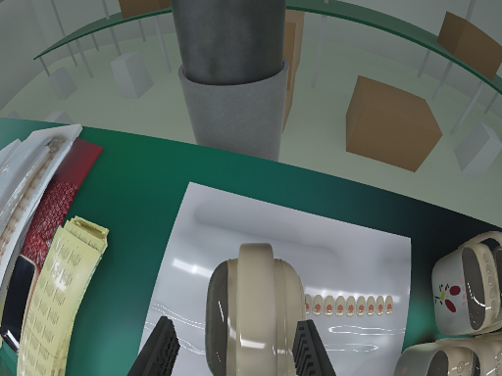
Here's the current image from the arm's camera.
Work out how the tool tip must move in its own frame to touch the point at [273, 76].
Right 4cm, up 19cm, forward 23cm.
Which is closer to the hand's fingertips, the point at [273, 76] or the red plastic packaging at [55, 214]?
The point at [273, 76].
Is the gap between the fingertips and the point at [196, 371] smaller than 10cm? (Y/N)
N.
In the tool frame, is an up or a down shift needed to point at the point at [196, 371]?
Down.
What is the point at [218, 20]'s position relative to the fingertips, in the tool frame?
Left 3cm, up 24cm, forward 15cm.
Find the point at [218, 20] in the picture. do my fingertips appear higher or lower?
Lower.
